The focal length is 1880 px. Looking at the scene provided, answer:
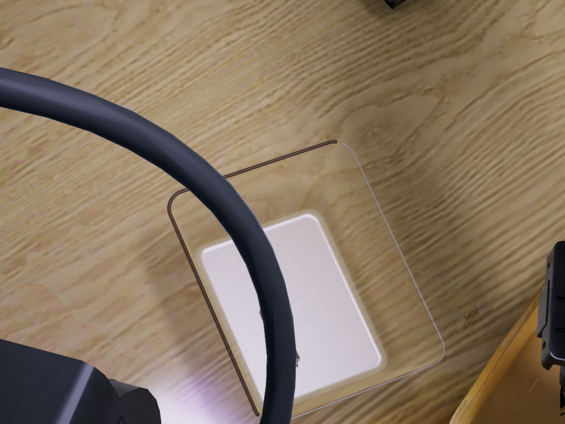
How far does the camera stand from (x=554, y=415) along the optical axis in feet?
3.332

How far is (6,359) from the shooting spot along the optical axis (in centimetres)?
50.4

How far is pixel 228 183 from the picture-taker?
52.6cm

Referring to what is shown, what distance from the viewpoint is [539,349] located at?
1.029m

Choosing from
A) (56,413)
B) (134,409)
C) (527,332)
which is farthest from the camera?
(527,332)

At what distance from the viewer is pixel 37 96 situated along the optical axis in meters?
0.495

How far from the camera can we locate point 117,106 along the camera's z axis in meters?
0.508

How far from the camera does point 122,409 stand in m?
0.519

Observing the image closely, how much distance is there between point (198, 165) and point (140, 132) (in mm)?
20

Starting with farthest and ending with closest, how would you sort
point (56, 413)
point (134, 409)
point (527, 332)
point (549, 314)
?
1. point (527, 332)
2. point (549, 314)
3. point (134, 409)
4. point (56, 413)

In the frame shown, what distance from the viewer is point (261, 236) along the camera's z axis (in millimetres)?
534

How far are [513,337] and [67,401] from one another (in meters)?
0.502

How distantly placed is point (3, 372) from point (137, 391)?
4.2cm

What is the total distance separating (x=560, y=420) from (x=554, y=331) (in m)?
0.159

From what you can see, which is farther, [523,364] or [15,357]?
[523,364]

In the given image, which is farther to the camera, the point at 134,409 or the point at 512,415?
the point at 512,415

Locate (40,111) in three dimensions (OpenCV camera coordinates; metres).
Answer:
(-0.064, -0.027, 0.498)

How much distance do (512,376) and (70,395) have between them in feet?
1.824

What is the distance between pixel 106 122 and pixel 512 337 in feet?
1.628

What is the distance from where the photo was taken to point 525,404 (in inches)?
39.98

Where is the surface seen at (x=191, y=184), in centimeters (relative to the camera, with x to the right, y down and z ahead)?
(-2.5, -0.8, 52.1)

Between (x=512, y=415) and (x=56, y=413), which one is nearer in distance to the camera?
(x=56, y=413)

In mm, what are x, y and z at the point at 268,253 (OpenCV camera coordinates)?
(-4, 12, 536)
